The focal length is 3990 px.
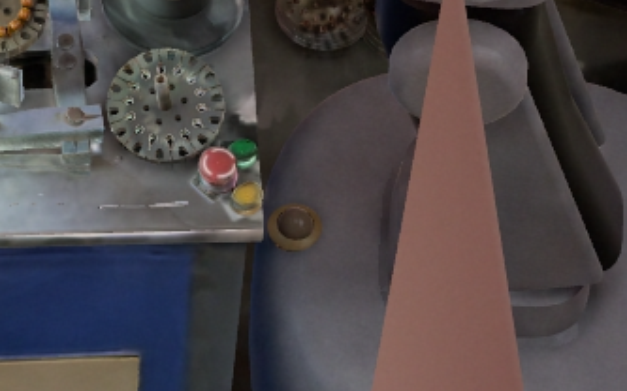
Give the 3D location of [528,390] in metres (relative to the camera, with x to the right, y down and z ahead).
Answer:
(0.242, 0.220, 4.499)

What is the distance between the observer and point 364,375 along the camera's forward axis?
4.50 meters

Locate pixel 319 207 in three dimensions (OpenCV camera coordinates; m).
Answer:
(0.007, 0.014, 4.611)

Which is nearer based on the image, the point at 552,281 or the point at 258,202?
the point at 258,202

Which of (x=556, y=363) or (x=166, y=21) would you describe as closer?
(x=166, y=21)

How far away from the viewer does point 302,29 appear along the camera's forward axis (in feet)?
16.53

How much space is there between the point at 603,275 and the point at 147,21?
75.8cm

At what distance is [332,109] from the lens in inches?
185.02

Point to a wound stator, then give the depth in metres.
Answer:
(23, 14), 3.960 metres

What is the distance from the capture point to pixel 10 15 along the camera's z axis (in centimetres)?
396.6

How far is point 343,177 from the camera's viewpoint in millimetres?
4635

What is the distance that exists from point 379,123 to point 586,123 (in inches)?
11.21

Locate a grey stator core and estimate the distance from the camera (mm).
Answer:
[164,98], 3991 mm

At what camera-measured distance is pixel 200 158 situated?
4005 mm

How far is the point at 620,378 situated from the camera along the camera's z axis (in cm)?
451.8

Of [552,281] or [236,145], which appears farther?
[552,281]

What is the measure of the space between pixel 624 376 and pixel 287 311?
1.278 feet

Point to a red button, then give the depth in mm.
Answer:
(217, 173), 3996 mm

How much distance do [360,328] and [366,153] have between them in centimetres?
23.8

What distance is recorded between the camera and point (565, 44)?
439.5cm
